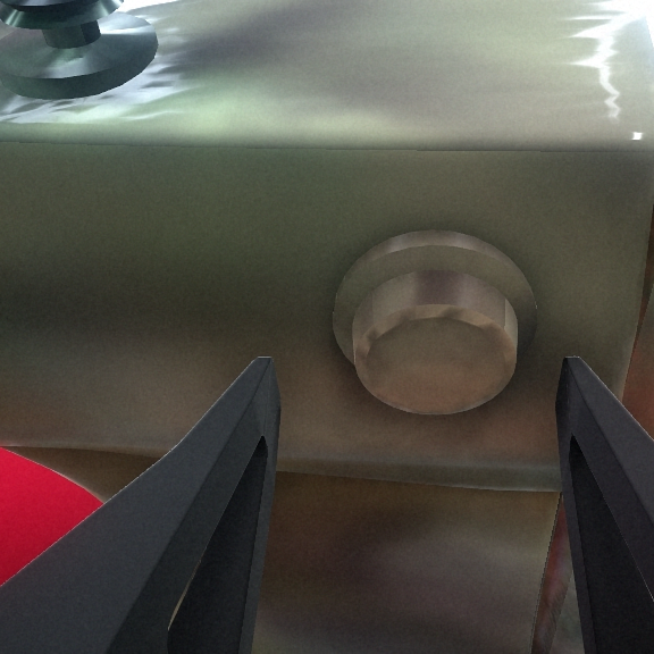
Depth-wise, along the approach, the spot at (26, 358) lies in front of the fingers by 13 mm.
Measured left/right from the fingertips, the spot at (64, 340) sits 74 mm left.
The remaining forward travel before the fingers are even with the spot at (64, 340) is 12 mm.
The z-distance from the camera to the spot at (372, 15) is 150 mm.
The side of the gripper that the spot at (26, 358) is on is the left.
